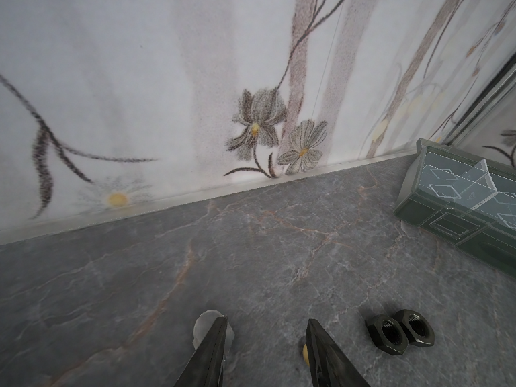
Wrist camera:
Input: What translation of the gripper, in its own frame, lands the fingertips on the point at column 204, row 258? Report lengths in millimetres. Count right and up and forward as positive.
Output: (-56, -17, 83)
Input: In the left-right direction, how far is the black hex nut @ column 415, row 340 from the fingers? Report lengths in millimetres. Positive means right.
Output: 111
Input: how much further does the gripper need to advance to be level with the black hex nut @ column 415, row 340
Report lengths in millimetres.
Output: 35
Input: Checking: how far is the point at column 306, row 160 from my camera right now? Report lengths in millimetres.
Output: 318
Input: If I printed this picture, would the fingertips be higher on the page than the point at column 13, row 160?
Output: no
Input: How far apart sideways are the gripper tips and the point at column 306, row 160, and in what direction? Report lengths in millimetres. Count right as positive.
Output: 87
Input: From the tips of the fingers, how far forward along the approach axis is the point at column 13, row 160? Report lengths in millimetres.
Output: 93
